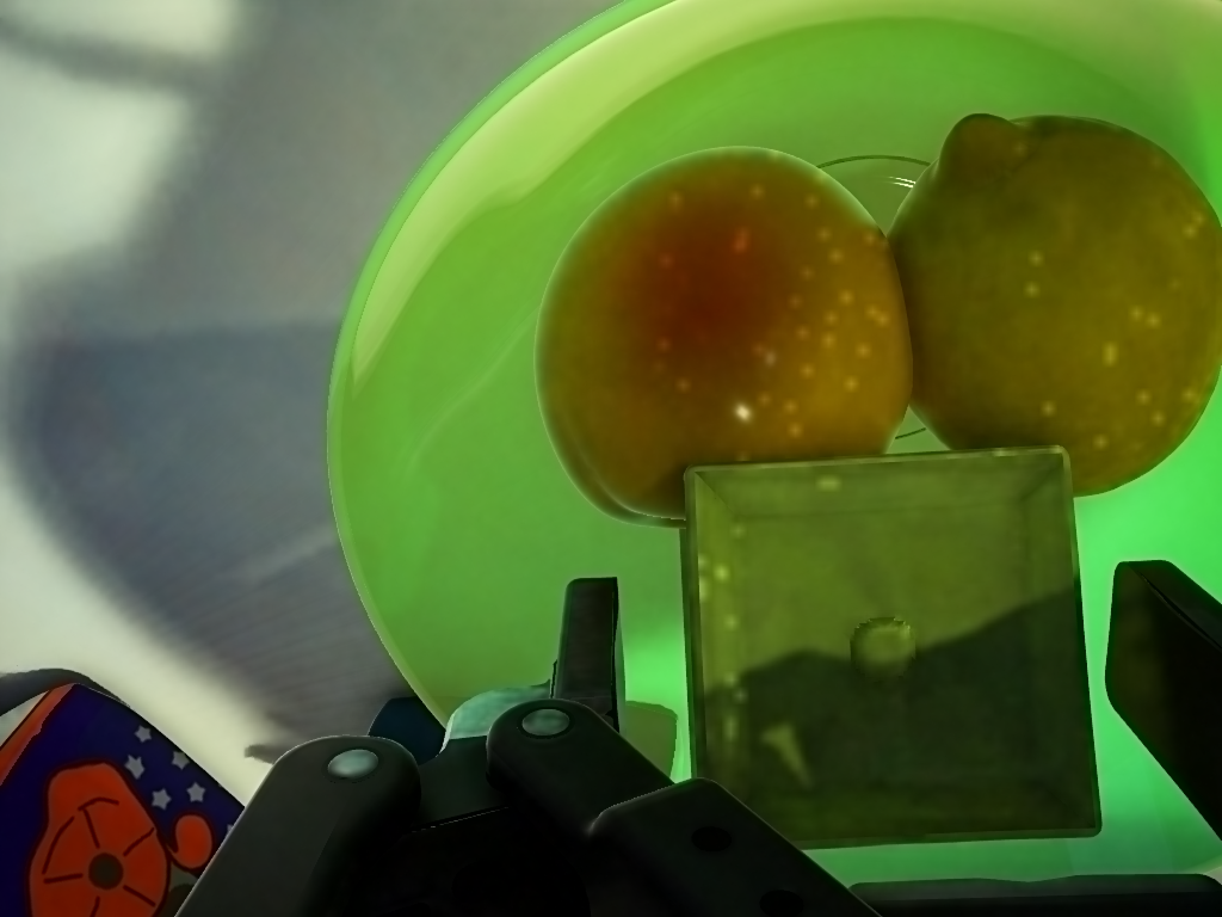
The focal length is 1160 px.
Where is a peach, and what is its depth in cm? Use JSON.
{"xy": [730, 253], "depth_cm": 16.1}
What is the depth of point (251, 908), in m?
0.090
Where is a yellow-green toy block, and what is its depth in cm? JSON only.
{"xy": [893, 660], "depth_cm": 15.8}
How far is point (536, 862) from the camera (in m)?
0.113
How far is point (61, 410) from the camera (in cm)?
25.5
